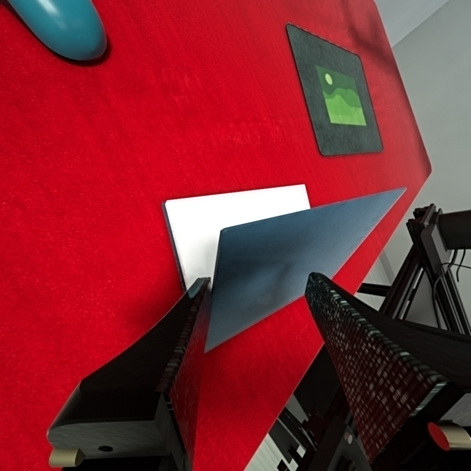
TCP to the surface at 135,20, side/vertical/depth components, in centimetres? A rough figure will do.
12 centimeters left; 21 centimeters up; 19 centimeters forward
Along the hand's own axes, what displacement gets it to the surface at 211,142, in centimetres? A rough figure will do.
4 centimeters left; 9 centimeters up; 16 centimeters forward
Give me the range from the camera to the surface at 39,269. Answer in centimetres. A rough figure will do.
roughly 14 centimeters
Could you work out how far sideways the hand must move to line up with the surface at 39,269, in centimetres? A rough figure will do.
17 centimeters left
